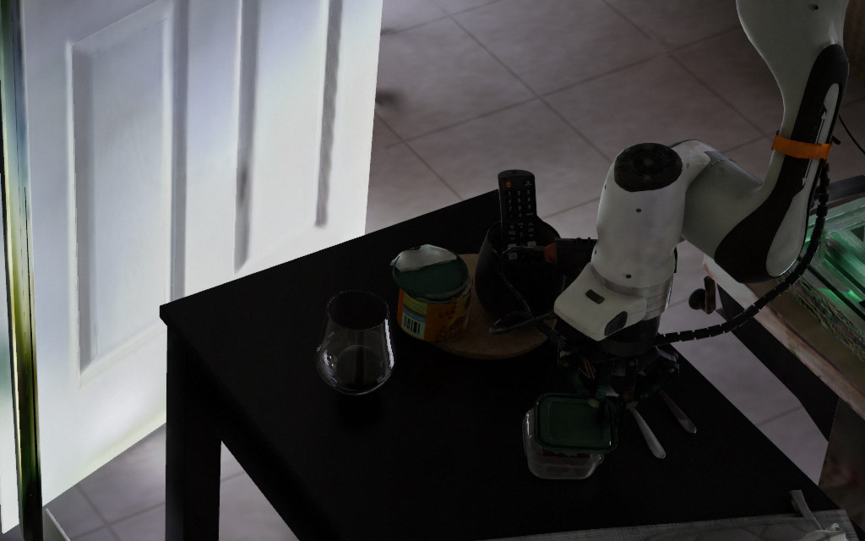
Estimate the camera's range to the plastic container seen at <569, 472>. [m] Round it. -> 2.5m
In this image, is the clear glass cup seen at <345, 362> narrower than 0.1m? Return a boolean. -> true
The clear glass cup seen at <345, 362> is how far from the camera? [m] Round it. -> 2.6m
